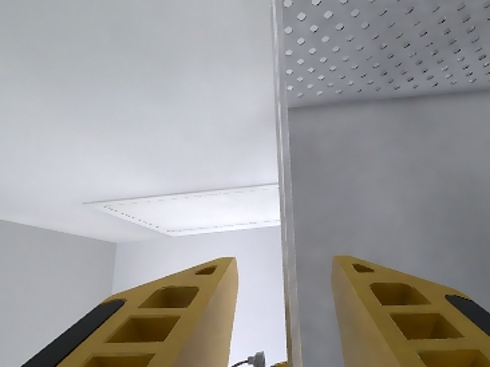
Query: Left or right of the claw is the white perforated basket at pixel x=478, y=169? Answer in a sentence.
Result: The white perforated basket lies to the gripper's right.
Query: Left or right of the claw is pixel x=304, y=323? Answer in a sentence.
Result: Pixel x=304, y=323 lies to the gripper's right.
Query: Is the white perforated basket beyond where the jaws end up after a 10cm advance along their pointing direction? Reply YES or NO.
Result: YES
Query: For the hand to aim right at pixel x=304, y=323, up or down according to its camera? Answer in a sentence.
Result: As shown by the wrist cam, the gripper reaches pixel x=304, y=323 in aim by moving down.
